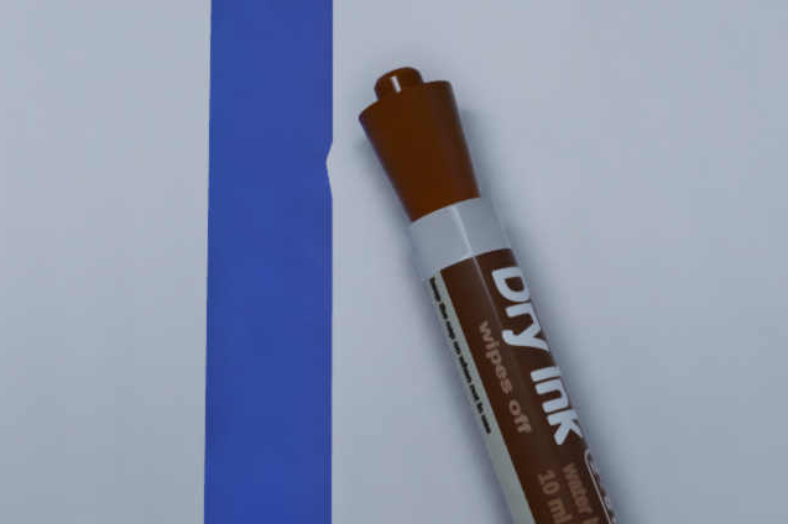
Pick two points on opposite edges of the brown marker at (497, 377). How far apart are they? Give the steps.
Actual size ≈ 1.7 cm
Edge pixels: (463, 391), (553, 356)
Size in pixels = √((553 - 463)² + (391 - 356)²) = 97 px
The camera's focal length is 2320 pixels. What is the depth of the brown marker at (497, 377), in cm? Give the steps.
Depth = focal length × actual size / size in pixels = 2320 × 1.7 / 97 = 40.7 cm
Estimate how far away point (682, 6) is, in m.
0.445
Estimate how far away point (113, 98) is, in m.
0.448
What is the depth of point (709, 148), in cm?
43.8
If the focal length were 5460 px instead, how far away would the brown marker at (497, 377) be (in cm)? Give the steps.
Depth = focal length × actual size / size in pixels = 5460 × 1.7 / 97 = 95.7 cm
